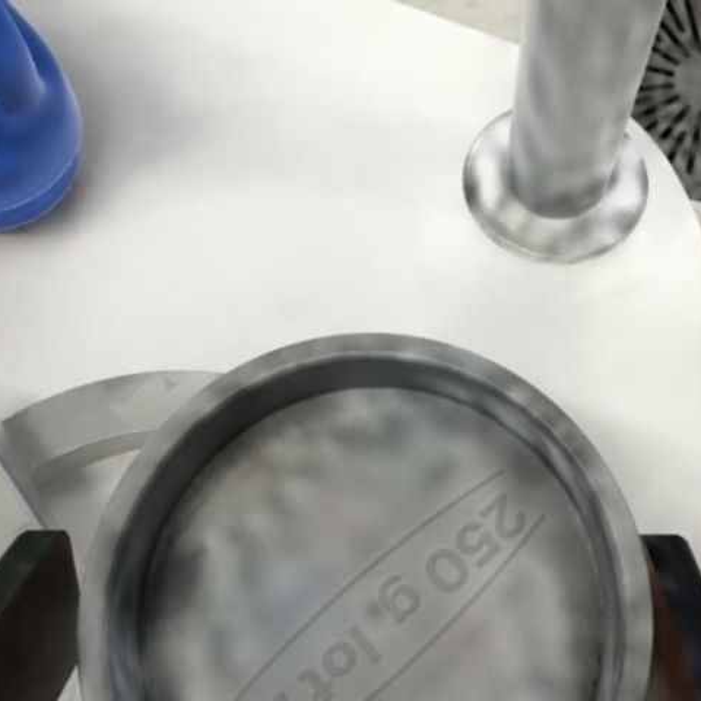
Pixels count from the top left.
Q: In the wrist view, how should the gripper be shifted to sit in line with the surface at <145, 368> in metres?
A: In the plane at right angles to the fingers, the tool must move to align with the surface at <145, 368> by 0.055 m to the left and 0.004 m up.
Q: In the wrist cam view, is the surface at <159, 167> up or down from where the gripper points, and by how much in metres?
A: To line the gripper up with the surface at <159, 167> in its own frame, it must move 0.043 m up.
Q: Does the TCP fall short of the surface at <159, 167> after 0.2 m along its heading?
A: nope
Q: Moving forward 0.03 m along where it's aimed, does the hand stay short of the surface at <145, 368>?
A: yep
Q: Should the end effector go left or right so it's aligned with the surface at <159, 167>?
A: The lateral correction needed for the surface at <159, 167> is to the left.
